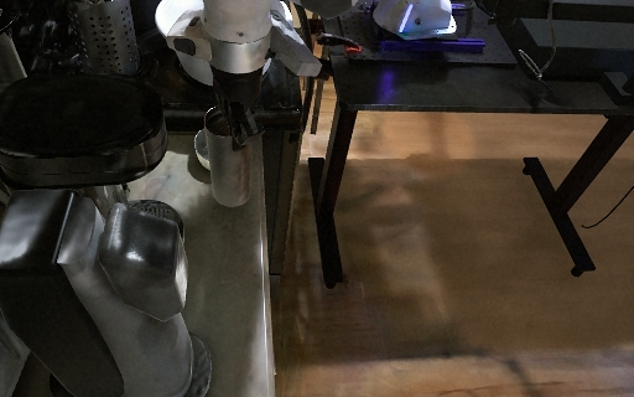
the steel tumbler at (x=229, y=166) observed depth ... 33.8 inches
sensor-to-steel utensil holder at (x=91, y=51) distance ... 40.5 inches
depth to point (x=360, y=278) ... 75.9 inches
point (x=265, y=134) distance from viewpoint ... 45.4 inches
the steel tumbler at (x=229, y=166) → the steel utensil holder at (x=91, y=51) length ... 16.7 inches
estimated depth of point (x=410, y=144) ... 95.2 inches
